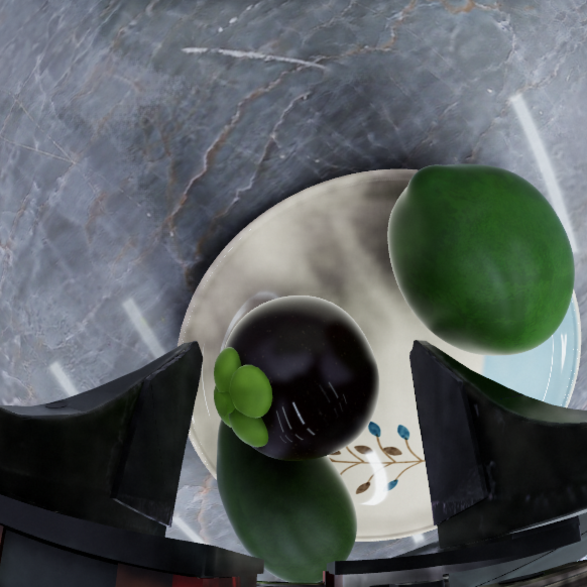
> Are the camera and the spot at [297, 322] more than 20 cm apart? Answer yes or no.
no
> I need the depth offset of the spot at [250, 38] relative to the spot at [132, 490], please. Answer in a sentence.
Compared with the spot at [132, 490], the spot at [250, 38] is farther from the lens by 6.1 cm.
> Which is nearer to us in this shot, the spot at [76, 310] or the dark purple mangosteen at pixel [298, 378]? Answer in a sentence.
Out of the spot at [76, 310] and the dark purple mangosteen at pixel [298, 378], closest to the camera is the dark purple mangosteen at pixel [298, 378].
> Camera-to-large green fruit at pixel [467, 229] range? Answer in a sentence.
The distance between the camera and the large green fruit at pixel [467, 229] comes out to 10.0 cm.
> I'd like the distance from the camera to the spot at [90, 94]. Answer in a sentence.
The estimated depth of the spot at [90, 94] from the camera is 15.4 cm.
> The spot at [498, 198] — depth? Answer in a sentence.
The range from the camera to the spot at [498, 198] is 9.9 cm.
